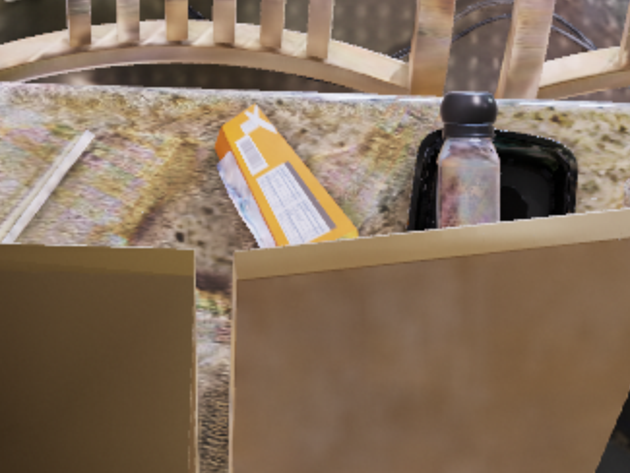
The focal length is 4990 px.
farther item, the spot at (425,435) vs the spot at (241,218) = spot at (241,218)
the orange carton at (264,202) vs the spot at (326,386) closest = spot at (326,386)
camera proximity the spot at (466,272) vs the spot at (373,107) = spot at (466,272)
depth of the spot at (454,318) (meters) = 3.17
